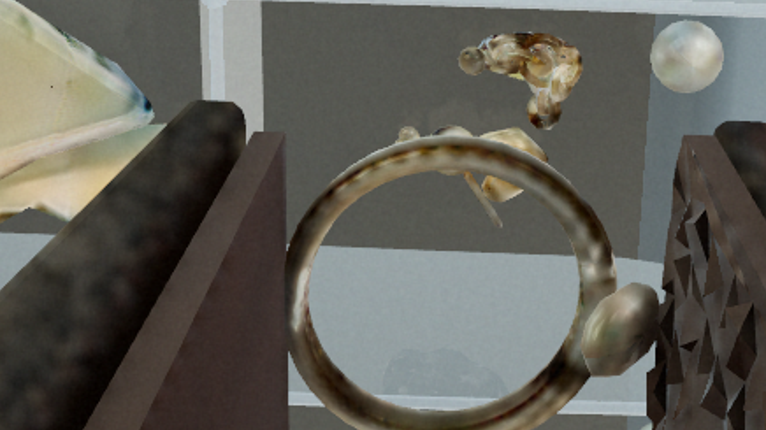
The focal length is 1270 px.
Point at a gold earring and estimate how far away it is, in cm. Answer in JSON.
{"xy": [540, 76], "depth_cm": 16.5}
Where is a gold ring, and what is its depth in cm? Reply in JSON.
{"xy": [608, 311], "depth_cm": 8.0}
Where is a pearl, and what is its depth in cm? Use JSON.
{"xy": [696, 67], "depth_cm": 16.0}
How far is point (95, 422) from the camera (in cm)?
4.6
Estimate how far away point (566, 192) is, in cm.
8.0
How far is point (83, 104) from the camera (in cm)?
16.0
